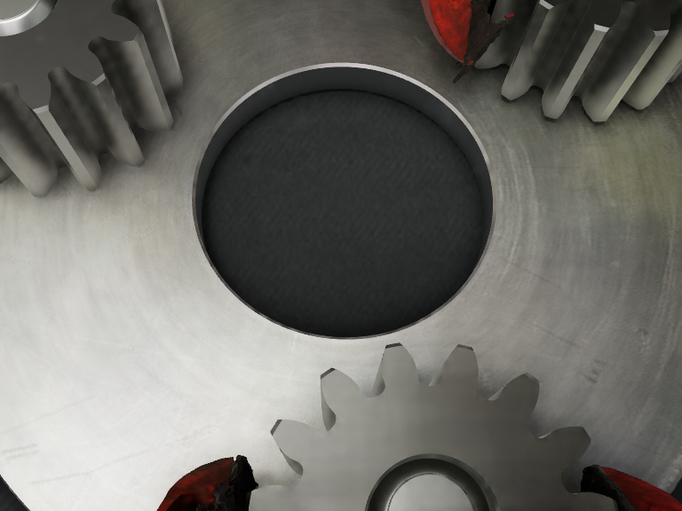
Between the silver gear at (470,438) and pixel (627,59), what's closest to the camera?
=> silver gear at (470,438)
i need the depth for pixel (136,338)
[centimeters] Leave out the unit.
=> 11.6
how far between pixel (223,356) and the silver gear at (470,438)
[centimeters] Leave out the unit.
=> 4.5
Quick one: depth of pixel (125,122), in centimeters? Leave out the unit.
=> 11.5
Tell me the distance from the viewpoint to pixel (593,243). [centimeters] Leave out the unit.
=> 12.4
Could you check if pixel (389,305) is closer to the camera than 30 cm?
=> Yes
